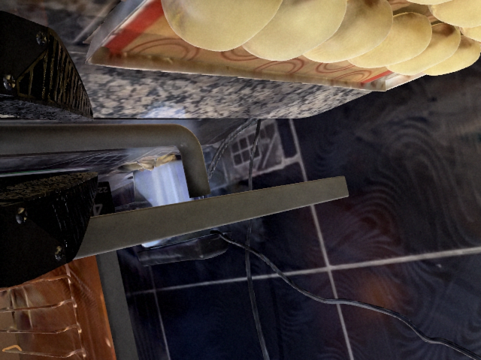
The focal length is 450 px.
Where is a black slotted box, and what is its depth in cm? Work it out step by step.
Location: (152, 256)
Edge pixels: (181, 241), (185, 260)
Size in the image = sqrt((185 - 181)^2 + (260 - 241)^2) = 19 px
Actual size: about 3.2 cm
Depth = focal length * actual size / size in the image = 450 * 3.2 / 19 = 75.8 cm
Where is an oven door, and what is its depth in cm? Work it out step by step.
Location: (252, 205)
Edge pixels: (204, 198), (211, 227)
Size in the image = sqrt((211 - 204)^2 + (227 - 198)^2) = 30 px
Actual size: about 1.8 cm
Depth = focal length * actual size / size in the image = 450 * 1.8 / 30 = 27.0 cm
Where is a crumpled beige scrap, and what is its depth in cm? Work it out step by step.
Location: (131, 167)
Edge pixels: (120, 170), (171, 160)
Size in the image = sqrt((171 - 120)^2 + (170 - 160)^2) = 52 px
Actual size: about 8.9 cm
Depth = focal length * actual size / size in the image = 450 * 8.9 / 52 = 77.0 cm
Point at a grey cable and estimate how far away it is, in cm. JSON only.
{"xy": [230, 136], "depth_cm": 65.7}
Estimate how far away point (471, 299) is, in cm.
49.9
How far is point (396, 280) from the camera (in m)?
0.559
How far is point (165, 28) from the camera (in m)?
0.242
